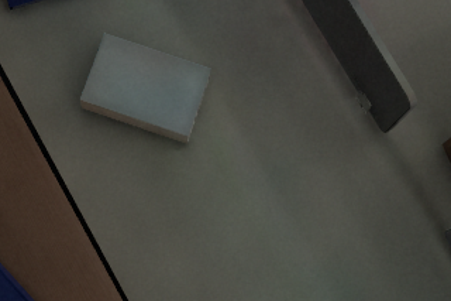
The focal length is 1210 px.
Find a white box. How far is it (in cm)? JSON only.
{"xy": [172, 93], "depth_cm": 264.5}
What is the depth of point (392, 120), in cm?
259.1
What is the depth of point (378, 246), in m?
2.663
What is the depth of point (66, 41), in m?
2.755
